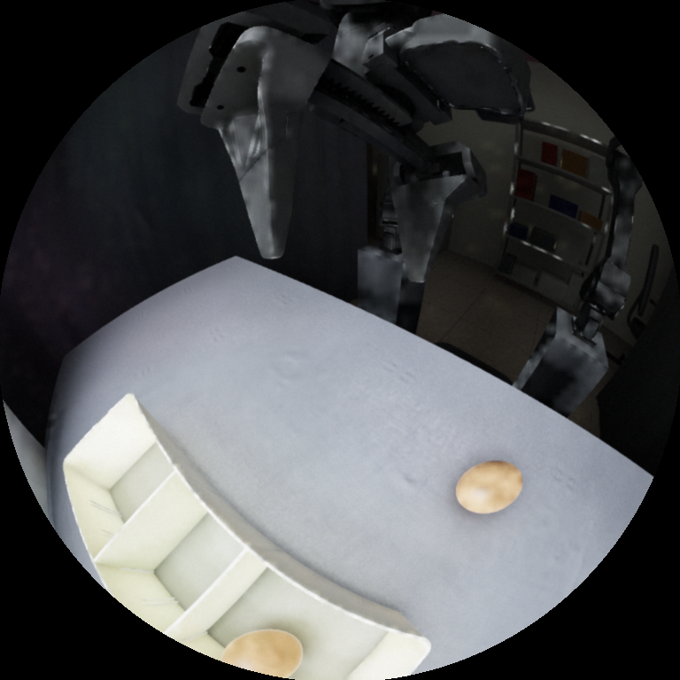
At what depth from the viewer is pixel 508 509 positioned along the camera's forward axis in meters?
0.129

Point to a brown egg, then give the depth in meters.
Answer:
(478, 494), 0.120 meters

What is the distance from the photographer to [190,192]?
0.714 m

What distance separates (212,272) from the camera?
0.526 metres

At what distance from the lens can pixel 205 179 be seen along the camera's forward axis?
71.6 centimetres

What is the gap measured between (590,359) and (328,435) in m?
0.473

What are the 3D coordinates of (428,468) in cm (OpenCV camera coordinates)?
(7.7, 11.1, 17.3)

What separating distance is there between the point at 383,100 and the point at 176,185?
3.383 feet

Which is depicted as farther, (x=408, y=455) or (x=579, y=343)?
(x=579, y=343)

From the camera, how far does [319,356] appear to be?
28.6cm

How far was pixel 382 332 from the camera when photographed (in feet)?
1.037

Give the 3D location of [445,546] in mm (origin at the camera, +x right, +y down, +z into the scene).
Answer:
(81, 158, 119)

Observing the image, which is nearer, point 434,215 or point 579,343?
point 434,215

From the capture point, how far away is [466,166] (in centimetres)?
10.3

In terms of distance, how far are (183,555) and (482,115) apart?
366 mm

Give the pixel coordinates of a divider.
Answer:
(181, 515)

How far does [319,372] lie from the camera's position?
0.872 ft

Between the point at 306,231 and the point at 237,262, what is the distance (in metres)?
0.805

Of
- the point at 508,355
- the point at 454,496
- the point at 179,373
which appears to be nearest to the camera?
the point at 454,496
